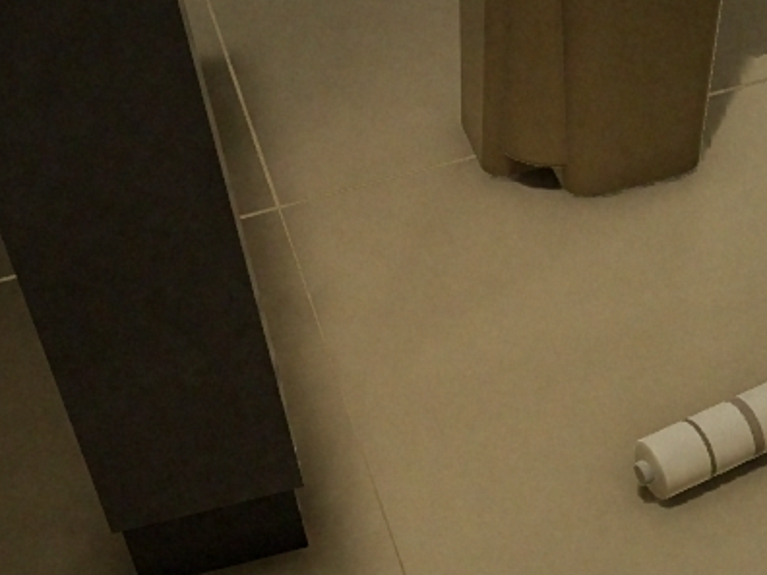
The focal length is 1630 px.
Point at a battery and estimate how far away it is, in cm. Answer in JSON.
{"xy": [744, 423], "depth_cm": 35.5}
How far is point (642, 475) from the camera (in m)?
0.35
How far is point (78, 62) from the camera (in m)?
0.28
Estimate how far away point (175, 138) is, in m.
0.29
